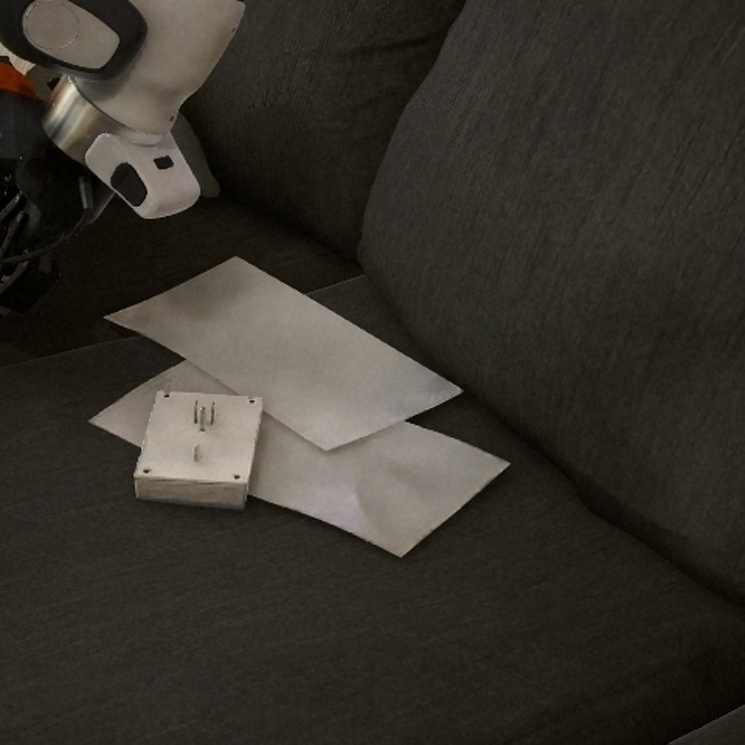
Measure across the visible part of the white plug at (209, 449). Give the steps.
Real size ≈ 8.2 cm
Edge pixels: (143, 441), (254, 455)
Size in pixels = √((254 - 143)² + (455 - 441)²) = 112 px
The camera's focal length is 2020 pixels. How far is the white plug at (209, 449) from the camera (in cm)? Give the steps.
Depth = focal length × real size / size in pixels = 2020 × 8.2 / 112 = 147.9 cm
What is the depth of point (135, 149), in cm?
147.9
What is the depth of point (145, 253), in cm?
175.9
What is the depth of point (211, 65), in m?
1.47
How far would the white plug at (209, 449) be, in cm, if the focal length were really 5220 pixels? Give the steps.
Depth = focal length × real size / size in pixels = 5220 × 8.2 / 112 = 382.2 cm
